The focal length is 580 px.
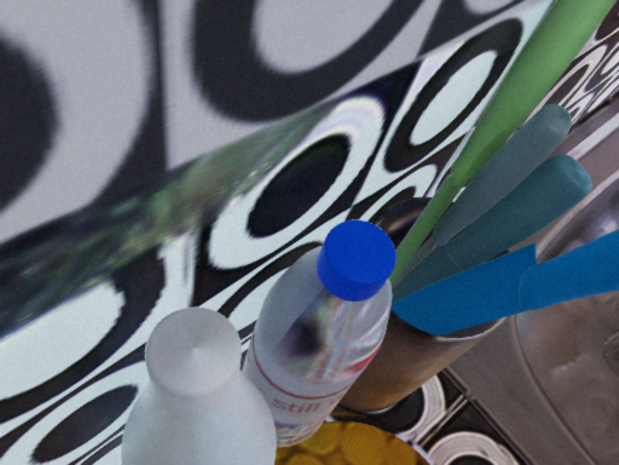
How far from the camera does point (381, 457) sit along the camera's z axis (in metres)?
0.41

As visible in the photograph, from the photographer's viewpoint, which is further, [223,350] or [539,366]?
[539,366]

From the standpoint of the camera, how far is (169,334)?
163 millimetres

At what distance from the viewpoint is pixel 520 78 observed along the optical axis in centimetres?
26.2

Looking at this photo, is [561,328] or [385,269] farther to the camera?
[561,328]

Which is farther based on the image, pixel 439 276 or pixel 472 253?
pixel 439 276

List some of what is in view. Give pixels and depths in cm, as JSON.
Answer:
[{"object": "long green utensil", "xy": [574, 21], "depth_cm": 24.1}]

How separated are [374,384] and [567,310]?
319mm

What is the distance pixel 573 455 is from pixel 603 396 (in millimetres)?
136

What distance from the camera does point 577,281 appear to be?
0.26 metres

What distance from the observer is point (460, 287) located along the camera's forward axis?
0.34 m

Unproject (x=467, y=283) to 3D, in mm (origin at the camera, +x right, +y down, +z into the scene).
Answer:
(91, 30, 333)

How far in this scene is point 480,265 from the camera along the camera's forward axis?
1.083 ft

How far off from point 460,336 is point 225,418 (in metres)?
0.22

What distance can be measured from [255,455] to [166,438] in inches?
1.96

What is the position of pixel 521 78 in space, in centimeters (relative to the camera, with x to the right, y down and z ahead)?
(9.6, -7.0, 26.1)

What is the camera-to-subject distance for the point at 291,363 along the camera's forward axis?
265 mm

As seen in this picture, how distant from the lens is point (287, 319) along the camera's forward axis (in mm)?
255
